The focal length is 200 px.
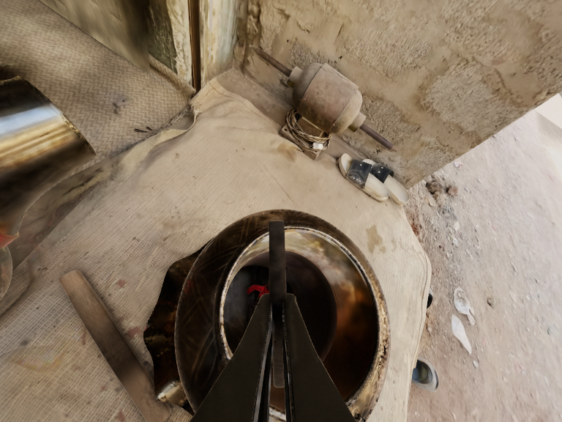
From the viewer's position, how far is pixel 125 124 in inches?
23.57

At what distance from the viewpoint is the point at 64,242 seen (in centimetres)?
41.2

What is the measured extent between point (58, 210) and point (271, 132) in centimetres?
60.7

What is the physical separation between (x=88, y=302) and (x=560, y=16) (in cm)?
109.0

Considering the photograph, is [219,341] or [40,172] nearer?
[219,341]

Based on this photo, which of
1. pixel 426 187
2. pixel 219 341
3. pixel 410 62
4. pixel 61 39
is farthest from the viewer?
pixel 426 187

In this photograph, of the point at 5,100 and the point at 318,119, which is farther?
the point at 318,119

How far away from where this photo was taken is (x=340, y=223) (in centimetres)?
66.3

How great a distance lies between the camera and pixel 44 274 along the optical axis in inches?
15.00

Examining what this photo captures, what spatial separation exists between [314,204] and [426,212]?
3.457 ft

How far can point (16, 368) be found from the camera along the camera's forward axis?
32.1 cm

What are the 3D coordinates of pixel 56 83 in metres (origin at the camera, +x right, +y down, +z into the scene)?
(-0.648, -0.367, 0.587)

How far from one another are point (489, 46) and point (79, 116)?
3.540 feet

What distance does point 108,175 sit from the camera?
50.5 cm

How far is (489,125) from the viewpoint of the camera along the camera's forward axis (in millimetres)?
599

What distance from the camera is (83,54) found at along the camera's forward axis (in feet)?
2.18

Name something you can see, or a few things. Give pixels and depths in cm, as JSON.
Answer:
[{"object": "long flat wooden plank", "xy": [129, 365], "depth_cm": 34.4}, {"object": "slipper", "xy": [381, 172], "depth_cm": 78.6}, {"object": "bench grinder", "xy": [314, 94], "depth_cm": 59.9}]

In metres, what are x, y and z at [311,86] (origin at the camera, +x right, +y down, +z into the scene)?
(0.088, -0.361, 0.592)
